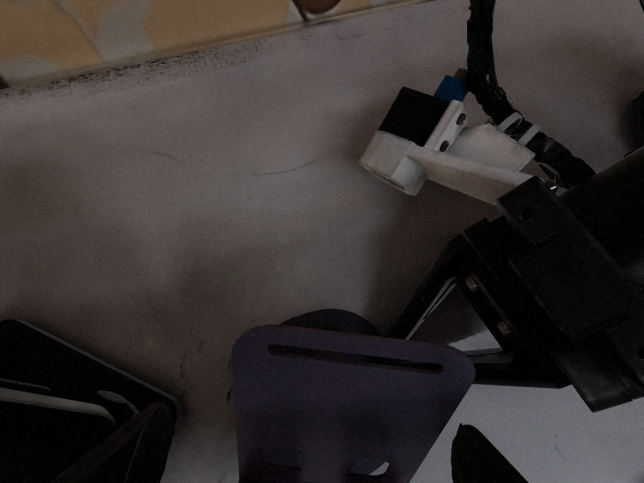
- I'm teleoperating. How do I nudge the gripper in its own frame to get to the spot at pixel x=298, y=102?
A) left 2.4 centimetres, then up 9.6 centimetres, then forward 20.3 centimetres
B) left 2.4 centimetres, then down 9.6 centimetres, then forward 20.3 centimetres
C) right 2.4 centimetres, then down 9.6 centimetres, then forward 20.3 centimetres
D) right 2.4 centimetres, then up 9.6 centimetres, then forward 20.3 centimetres
- A
- I'm teleoperating. How do I nudge the gripper in its own frame to get to the spot at pixel x=560, y=39?
A) right 21.2 centimetres, then down 15.2 centimetres, then forward 27.9 centimetres
B) right 21.2 centimetres, then up 15.2 centimetres, then forward 27.9 centimetres
C) left 21.2 centimetres, then down 15.2 centimetres, then forward 27.9 centimetres
D) left 21.2 centimetres, then up 15.2 centimetres, then forward 27.9 centimetres
- B
- Do you know how far the fingertips are from the spot at pixel x=582, y=415?
A) 16.1 centimetres
B) 6.9 centimetres
C) 10.6 centimetres
- A
